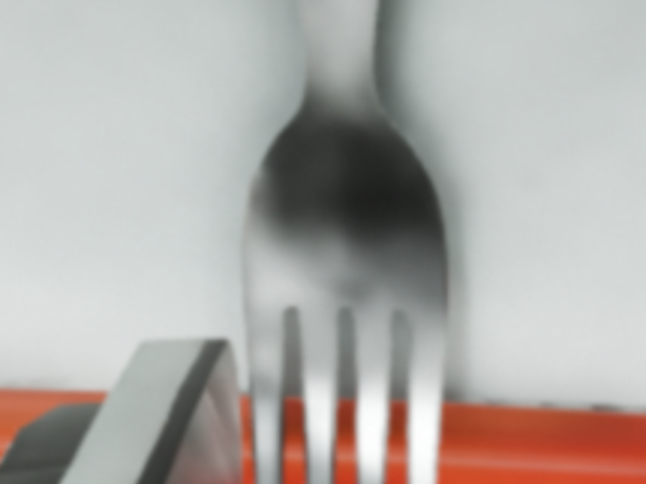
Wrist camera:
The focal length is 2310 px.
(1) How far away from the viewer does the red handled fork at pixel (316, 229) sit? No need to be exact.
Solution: About 11 inches.
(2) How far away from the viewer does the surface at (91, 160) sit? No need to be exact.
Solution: About 11 inches.
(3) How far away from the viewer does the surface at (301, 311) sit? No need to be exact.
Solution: About 11 inches.
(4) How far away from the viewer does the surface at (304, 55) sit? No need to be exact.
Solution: About 10 inches.
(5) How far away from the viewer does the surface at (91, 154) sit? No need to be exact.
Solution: About 11 inches.
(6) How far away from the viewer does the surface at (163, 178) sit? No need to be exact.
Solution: About 11 inches.
